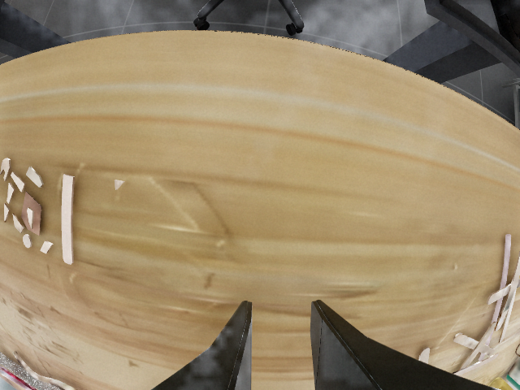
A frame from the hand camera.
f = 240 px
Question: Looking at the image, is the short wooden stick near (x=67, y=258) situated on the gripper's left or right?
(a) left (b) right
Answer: (a)

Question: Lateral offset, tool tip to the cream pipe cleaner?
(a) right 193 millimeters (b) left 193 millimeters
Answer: (b)

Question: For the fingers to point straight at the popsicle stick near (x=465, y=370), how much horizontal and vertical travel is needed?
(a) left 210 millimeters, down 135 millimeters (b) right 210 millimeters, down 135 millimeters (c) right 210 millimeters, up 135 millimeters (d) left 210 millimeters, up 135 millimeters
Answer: (b)

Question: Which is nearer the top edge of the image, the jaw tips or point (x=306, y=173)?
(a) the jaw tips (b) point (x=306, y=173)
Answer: (b)

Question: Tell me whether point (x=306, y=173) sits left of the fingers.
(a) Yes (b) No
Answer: (b)

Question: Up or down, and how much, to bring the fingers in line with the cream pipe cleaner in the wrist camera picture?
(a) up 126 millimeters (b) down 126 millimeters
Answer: (b)

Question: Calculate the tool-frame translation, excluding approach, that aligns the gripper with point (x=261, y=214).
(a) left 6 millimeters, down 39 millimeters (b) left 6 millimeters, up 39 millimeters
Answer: (b)

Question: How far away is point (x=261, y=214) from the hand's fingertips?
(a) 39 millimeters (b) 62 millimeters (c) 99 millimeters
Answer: (b)

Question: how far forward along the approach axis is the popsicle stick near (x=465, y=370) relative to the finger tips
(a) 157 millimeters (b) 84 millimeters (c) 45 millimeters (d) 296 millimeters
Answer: (b)

